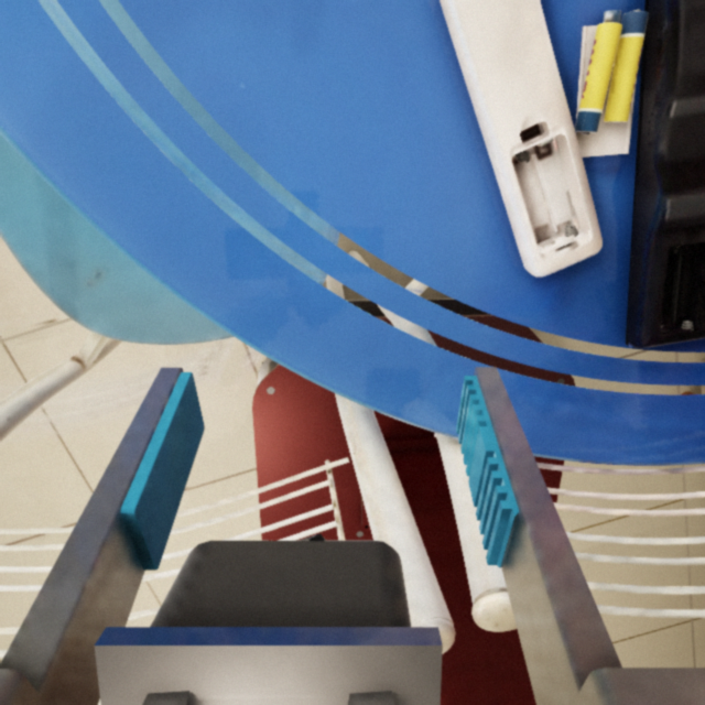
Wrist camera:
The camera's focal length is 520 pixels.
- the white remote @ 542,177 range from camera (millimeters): 247
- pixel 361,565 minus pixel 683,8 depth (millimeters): -165
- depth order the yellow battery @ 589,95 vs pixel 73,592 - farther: yellow battery @ 589,95
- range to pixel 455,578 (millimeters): 582
